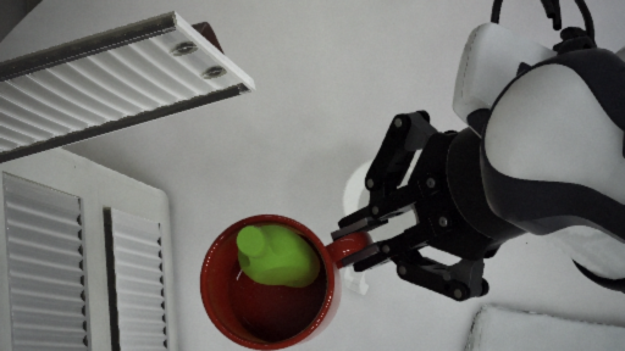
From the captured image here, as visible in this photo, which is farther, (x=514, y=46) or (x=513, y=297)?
(x=513, y=297)

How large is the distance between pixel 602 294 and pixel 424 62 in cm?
26.9

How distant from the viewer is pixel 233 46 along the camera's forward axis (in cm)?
171.5

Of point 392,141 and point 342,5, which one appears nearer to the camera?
point 392,141

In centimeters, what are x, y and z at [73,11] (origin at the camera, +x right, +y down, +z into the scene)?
(-22.9, -15.8, 174.1)

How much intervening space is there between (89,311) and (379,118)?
1.352ft

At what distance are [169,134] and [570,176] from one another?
0.875m

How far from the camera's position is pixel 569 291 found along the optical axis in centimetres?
164.7

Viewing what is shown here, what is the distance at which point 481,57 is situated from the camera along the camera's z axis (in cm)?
104.0

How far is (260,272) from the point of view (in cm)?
116.0

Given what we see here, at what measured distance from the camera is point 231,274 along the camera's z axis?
4.103 ft

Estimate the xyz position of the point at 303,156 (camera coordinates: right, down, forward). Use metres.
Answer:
(-0.009, -0.018, 1.695)

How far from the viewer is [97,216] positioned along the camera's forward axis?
4.701 ft

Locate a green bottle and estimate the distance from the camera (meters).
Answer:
[292,266], 1.166 meters

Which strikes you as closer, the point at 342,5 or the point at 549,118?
the point at 549,118

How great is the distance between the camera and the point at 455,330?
1658 millimetres

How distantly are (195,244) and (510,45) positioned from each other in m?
0.698

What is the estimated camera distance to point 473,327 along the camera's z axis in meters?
1.651
